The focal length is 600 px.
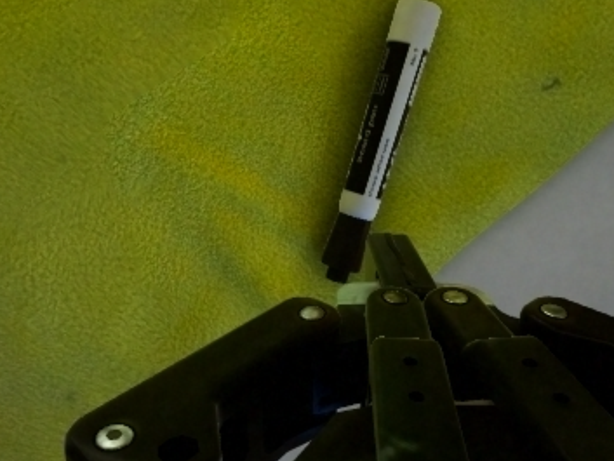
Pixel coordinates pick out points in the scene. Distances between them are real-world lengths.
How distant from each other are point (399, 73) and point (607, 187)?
0.406 feet

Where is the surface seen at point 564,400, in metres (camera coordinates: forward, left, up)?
(0.091, -0.038, -0.025)

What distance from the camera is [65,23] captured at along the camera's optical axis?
0.246 metres

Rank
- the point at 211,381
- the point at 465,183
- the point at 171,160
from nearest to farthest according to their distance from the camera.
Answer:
1. the point at 211,381
2. the point at 171,160
3. the point at 465,183

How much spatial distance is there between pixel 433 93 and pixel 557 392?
20.3 centimetres

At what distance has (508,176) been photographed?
0.938 feet

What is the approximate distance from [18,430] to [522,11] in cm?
29.7

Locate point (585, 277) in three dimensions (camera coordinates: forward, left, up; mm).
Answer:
(305, -137, -24)

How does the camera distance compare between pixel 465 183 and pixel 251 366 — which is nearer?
pixel 251 366

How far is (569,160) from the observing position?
29.3 centimetres

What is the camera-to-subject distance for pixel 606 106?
28.7 cm

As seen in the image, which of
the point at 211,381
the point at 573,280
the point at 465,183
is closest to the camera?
the point at 211,381

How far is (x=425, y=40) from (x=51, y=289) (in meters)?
0.192

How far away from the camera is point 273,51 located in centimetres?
26.0

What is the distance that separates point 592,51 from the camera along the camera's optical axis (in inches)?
11.06

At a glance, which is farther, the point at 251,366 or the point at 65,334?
the point at 65,334

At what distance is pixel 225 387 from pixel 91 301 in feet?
0.618

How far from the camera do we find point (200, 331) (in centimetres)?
27.5

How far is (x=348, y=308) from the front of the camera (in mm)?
132

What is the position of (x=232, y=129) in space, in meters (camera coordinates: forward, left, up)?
(0.263, 0.033, 0.044)

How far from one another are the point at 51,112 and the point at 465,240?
194 millimetres

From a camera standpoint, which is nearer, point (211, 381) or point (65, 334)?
point (211, 381)

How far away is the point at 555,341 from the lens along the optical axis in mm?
116
